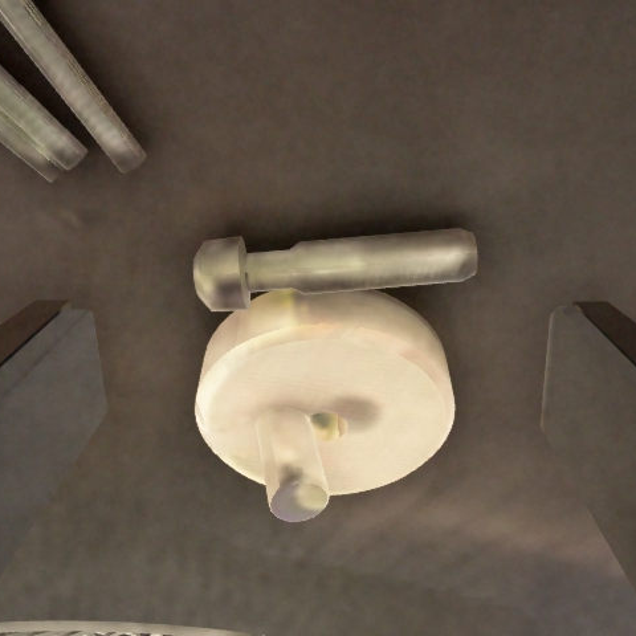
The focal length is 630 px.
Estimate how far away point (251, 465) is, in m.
0.106
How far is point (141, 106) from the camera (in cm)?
7.8
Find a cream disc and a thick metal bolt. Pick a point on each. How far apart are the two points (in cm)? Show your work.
Cream disc: pixel (305, 418), depth ~ 9.6 cm
Thick metal bolt: pixel (231, 285), depth ~ 8.4 cm
Difference in the image plane ~ 2.2 cm
Depth difference = 9.6 - 8.4 = 1.2 cm
Total distance = sqrt(difference in the image plane**2 + depth difference**2) = sqrt(2.2**2 + 1.2**2) = 2.5 cm
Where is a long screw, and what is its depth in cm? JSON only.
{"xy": [41, 126], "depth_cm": 7.6}
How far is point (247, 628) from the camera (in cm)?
17.9
